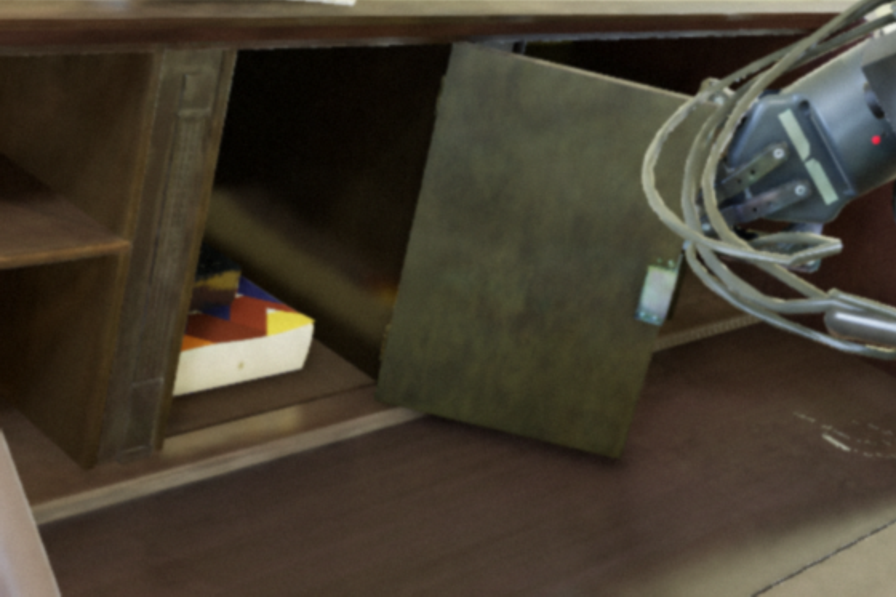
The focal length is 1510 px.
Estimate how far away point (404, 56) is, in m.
0.871
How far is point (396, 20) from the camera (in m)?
0.772
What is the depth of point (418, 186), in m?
0.874
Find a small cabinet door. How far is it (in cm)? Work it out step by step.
Position in the image: (522, 335)
Edge pixels: (412, 219), (676, 282)
Apparent size = sqrt((676 - 412)^2 + (282 - 219)^2) = 271 px
Real size: about 15.4 cm
Depth = focal length * real size / apparent size = 1510 * 15.4 / 271 = 85.8 cm
